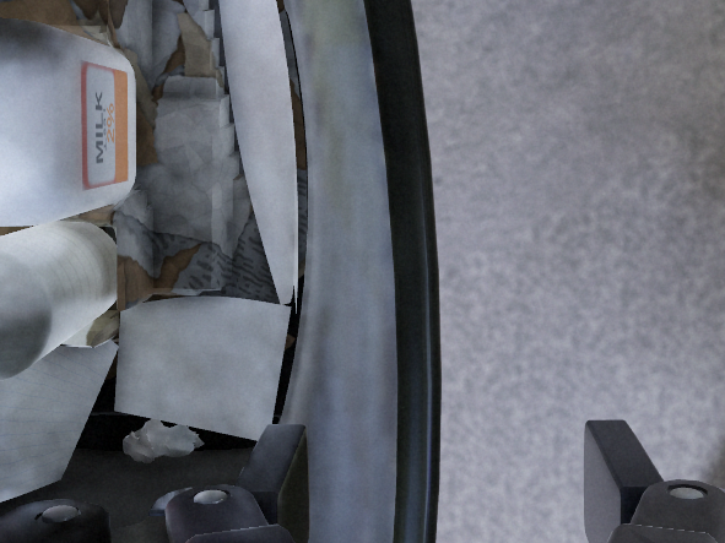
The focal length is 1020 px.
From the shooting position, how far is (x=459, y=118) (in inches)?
29.61

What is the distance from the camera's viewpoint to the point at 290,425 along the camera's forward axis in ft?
0.585

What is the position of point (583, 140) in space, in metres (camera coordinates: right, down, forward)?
(0.167, -0.099, 0.758)

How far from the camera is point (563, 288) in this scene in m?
0.771

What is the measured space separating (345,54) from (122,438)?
0.527m

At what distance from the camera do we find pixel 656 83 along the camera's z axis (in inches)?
29.75

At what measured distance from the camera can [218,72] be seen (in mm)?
638

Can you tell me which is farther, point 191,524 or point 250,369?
point 250,369

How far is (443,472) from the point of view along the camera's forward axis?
0.785 m

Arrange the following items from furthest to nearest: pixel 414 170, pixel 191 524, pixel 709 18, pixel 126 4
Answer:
pixel 709 18, pixel 126 4, pixel 414 170, pixel 191 524

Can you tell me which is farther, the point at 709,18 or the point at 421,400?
the point at 709,18

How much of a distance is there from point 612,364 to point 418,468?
0.633m

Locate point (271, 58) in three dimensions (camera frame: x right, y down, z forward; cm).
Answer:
(-5.4, -12.7, 61.3)

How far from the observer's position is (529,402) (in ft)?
2.563

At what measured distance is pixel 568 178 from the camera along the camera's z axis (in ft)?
2.498

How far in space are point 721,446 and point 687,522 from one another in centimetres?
72.3

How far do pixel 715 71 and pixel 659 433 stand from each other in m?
0.284
